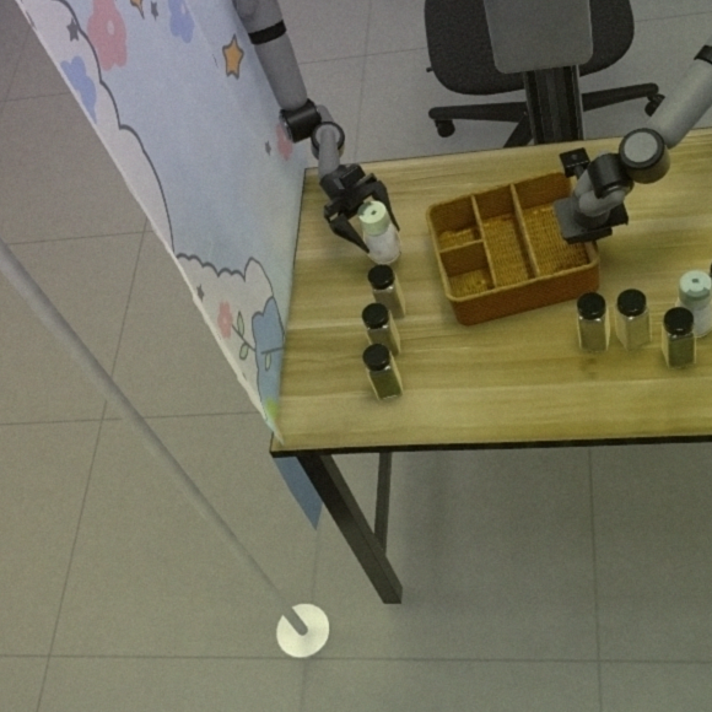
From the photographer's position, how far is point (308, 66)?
3.386 metres

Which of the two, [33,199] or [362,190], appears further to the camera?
[33,199]

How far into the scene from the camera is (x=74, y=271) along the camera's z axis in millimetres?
3163

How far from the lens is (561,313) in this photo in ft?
6.024

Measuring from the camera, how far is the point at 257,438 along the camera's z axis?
2.736m

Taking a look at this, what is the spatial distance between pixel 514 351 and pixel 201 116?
0.613 metres

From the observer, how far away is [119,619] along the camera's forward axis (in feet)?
8.425

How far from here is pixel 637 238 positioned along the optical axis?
1.878 metres

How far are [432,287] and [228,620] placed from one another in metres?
0.995

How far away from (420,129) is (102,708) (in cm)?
170.8

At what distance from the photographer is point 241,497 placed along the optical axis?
2.661m

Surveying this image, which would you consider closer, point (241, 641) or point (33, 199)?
point (241, 641)

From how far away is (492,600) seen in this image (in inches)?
94.26

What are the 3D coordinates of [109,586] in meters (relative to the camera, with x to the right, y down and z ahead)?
(-0.564, 0.527, 2.618)

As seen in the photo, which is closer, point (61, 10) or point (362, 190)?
point (61, 10)

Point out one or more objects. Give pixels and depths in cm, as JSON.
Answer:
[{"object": "brown powder jar", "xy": [600, 333], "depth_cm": 173.4}, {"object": "green herb jar", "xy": [674, 354], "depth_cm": 170.1}, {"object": "spice jar", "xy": [632, 330], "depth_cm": 172.2}, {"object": "white bottle", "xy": [386, 252], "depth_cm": 187.9}]

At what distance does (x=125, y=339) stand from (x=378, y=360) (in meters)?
1.407

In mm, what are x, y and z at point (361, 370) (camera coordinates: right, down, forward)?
(9, 23, 1867)
